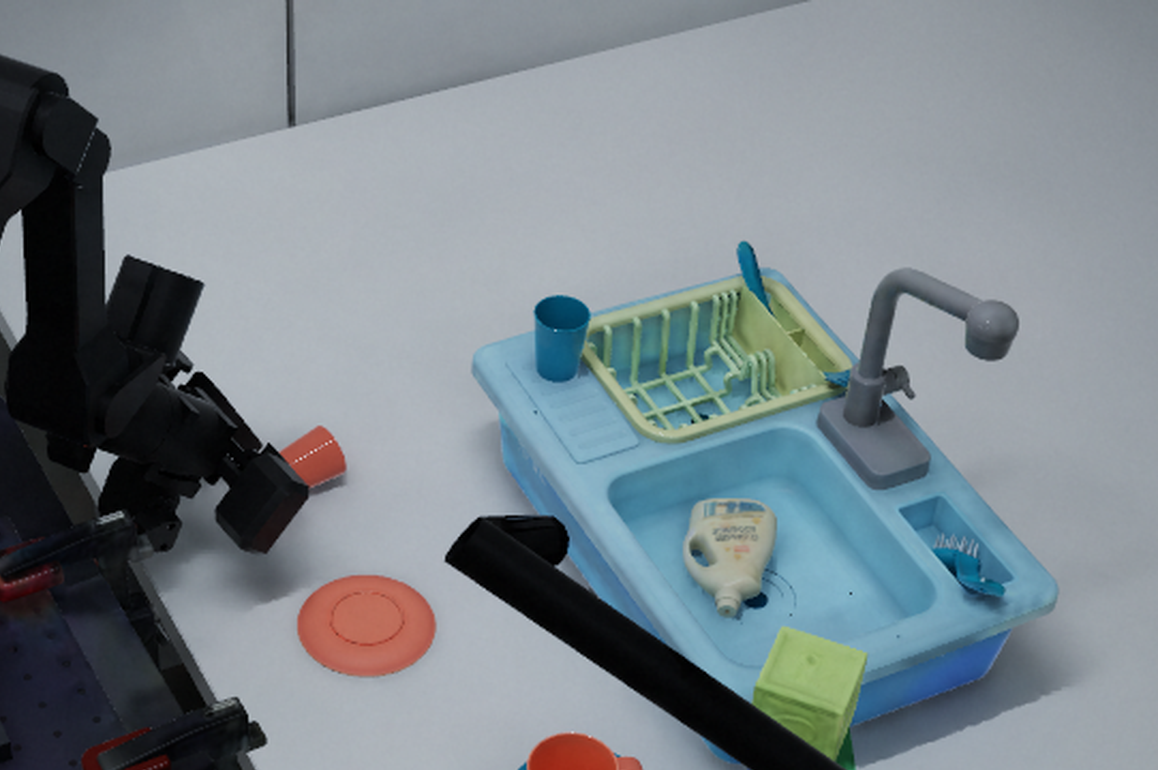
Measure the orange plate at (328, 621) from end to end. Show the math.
Real size ≈ 9.8 cm
Edge pixels: (297, 626), (436, 626)
Size in pixels = 436 - 297 = 139 px
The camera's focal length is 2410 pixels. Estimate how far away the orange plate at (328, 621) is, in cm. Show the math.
Depth = focal length * real size / size in pixels = 2410 * 9.8 / 139 = 169.9 cm
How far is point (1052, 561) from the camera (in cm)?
179.2
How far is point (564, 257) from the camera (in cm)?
202.1
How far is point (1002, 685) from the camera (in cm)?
170.0
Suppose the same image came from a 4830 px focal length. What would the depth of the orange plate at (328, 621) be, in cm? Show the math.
Depth = focal length * real size / size in pixels = 4830 * 9.8 / 139 = 340.5 cm
